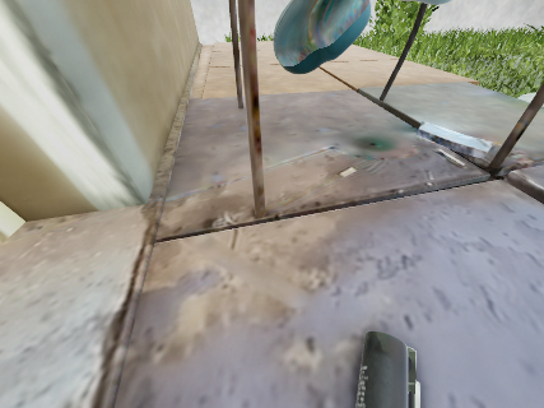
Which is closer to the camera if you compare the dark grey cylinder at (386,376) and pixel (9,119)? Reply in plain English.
The nearer one is the dark grey cylinder at (386,376).
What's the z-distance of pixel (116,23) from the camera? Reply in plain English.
Looks like 0.36 meters.
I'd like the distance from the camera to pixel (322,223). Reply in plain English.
0.31 meters.
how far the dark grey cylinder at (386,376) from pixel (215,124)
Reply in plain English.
The distance is about 0.61 meters.
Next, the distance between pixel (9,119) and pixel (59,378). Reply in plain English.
I get 0.26 meters.
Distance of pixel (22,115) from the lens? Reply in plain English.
The camera is 0.24 meters from pixel (22,115).
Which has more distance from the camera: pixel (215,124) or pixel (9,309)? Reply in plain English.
It would be pixel (215,124).
